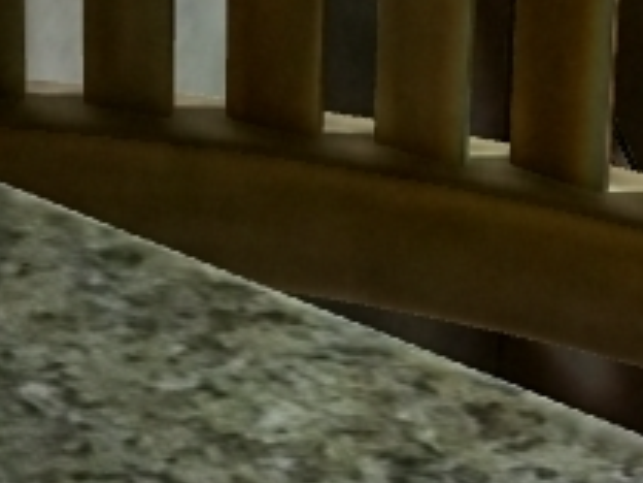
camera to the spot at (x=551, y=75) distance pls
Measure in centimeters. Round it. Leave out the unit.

155

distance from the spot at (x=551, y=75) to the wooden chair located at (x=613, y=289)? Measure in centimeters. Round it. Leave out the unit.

7

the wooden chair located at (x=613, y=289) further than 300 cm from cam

No

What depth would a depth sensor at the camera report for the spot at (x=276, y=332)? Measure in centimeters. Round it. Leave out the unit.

109

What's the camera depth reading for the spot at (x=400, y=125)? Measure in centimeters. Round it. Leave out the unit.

158

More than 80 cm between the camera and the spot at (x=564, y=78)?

Yes

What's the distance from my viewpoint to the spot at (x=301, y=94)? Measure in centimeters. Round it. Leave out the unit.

158

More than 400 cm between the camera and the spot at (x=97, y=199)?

No

